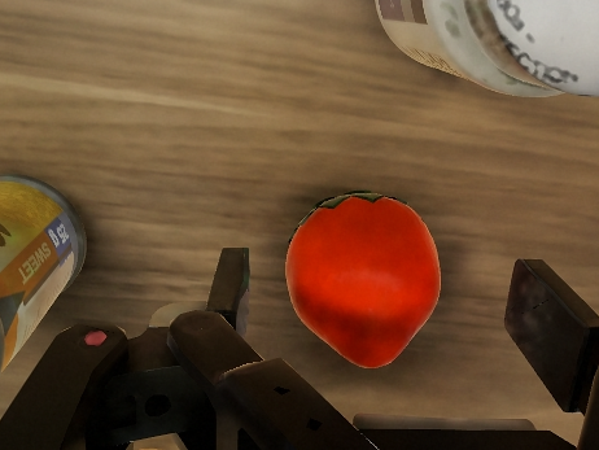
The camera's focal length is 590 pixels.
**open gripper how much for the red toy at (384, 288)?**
1.7 inches

